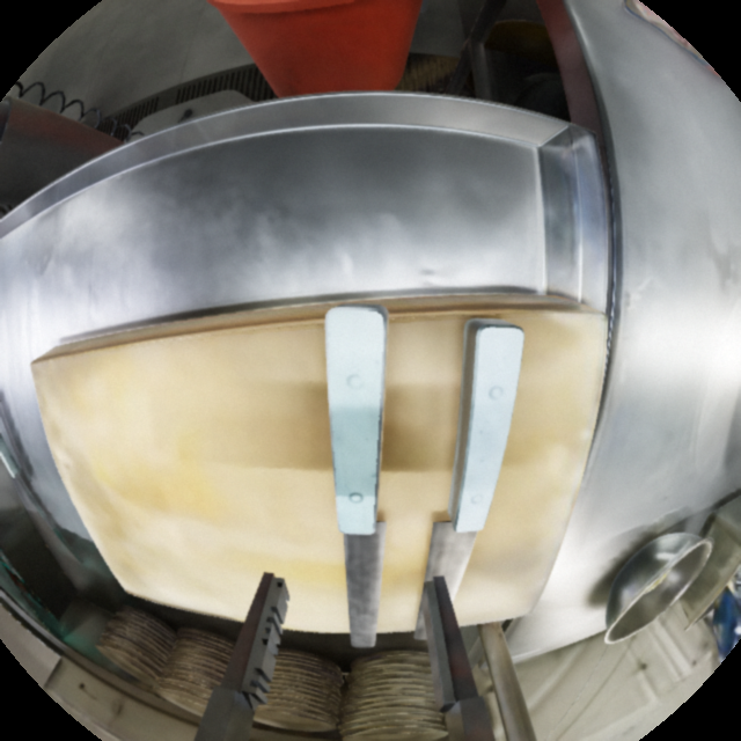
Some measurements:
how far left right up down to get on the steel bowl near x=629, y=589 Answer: Roughly 338mm right and 242mm down.
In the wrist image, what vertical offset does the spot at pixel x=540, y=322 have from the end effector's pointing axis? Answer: Move 77mm up.
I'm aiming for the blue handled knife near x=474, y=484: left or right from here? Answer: For the blue handled knife near x=474, y=484, it's right.
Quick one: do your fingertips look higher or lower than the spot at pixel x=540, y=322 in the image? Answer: In the image, the fingertips appear lower than the spot at pixel x=540, y=322.
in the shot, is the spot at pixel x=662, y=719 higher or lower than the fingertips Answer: In the shot, the spot at pixel x=662, y=719 appears lower than the fingertips.
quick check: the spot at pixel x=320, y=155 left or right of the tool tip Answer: The answer is left.
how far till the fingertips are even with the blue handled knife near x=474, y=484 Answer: Roughly 72mm ahead of the tips.
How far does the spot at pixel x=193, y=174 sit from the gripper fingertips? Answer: 265mm from the fingertips.
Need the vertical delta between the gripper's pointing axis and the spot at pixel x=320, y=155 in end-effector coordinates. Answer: 184mm up.
